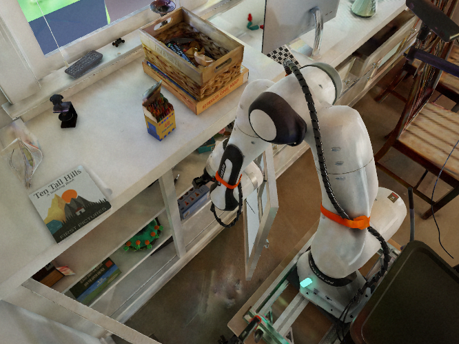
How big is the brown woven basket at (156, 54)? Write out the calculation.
Physical span ≈ 33.4 cm
Edges: (152, 21), (232, 81)
Apparent span = √((232 - 152)² + (81 - 21)²) = 100 px
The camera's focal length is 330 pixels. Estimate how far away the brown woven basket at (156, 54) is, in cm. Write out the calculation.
Depth = focal length · physical span / apparent span = 330 · 33.4 / 100 = 110.2 cm
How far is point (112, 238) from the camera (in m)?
1.26
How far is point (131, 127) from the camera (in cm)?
107.3
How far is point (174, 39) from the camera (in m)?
1.19
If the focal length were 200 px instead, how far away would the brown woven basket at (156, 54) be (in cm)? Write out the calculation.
Depth = focal length · physical span / apparent span = 200 · 33.4 / 100 = 66.8 cm
